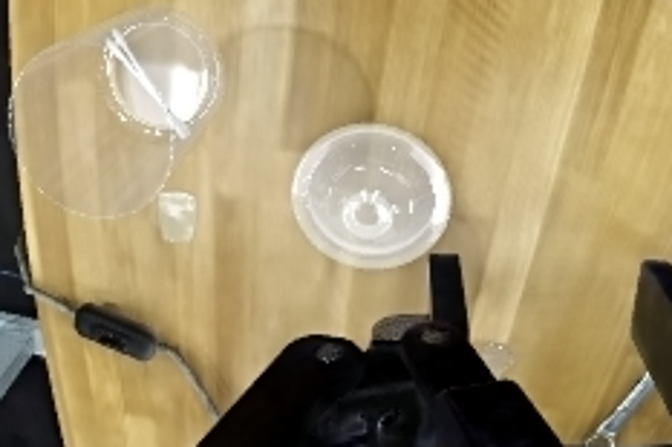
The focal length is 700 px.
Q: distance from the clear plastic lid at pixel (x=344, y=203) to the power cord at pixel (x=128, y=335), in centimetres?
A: They're about 19.3 cm apart.
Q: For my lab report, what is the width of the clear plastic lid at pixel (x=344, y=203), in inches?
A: That'd be about 3.7 in.
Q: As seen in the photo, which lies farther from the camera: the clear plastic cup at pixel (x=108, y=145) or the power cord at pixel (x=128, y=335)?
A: The more distant is the power cord.
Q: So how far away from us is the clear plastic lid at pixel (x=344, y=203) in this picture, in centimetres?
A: Around 38.6 cm.
